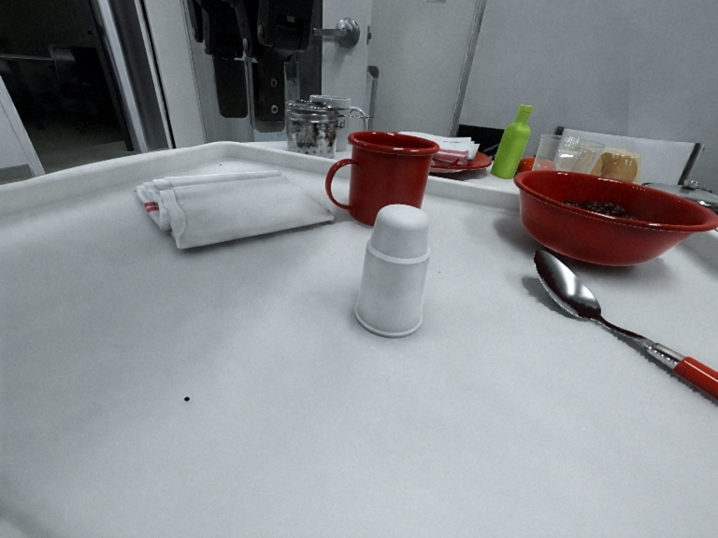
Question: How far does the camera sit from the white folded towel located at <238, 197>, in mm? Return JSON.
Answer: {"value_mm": 332}

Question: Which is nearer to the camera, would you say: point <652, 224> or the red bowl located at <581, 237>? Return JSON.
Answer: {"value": "point <652, 224>"}

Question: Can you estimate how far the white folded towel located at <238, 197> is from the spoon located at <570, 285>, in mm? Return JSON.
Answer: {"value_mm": 323}

